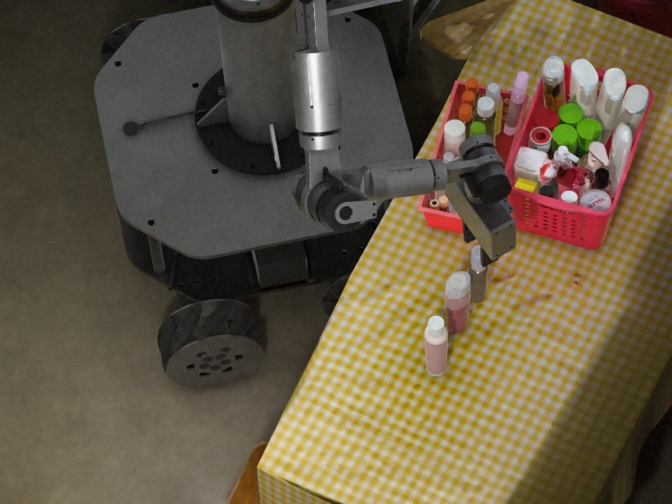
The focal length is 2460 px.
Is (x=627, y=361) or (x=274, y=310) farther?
(x=274, y=310)

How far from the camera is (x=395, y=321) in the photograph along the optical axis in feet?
13.133

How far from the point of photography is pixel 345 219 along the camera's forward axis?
11.182ft

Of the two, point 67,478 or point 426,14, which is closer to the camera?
point 67,478

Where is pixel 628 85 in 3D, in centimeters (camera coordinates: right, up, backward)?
(48.2, 27.5, -405.7)

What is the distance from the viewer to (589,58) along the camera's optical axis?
4257 mm

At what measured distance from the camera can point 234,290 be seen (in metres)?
4.363

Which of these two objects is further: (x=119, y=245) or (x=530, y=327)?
(x=119, y=245)

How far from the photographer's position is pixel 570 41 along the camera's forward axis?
427.6cm

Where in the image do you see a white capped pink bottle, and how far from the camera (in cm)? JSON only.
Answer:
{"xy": [462, 304], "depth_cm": 390.3}

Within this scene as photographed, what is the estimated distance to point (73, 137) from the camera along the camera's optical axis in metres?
4.717

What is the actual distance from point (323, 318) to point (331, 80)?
1175mm

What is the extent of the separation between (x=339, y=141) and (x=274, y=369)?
3.601 ft

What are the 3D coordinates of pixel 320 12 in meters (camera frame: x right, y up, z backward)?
(-0.021, 0.326, -3.351)

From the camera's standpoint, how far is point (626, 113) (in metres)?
3.984

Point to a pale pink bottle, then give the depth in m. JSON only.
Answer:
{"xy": [432, 348], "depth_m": 3.865}

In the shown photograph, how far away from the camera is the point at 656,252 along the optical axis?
405.4 cm

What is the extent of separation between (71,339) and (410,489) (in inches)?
35.62

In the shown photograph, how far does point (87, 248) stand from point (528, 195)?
1006 mm
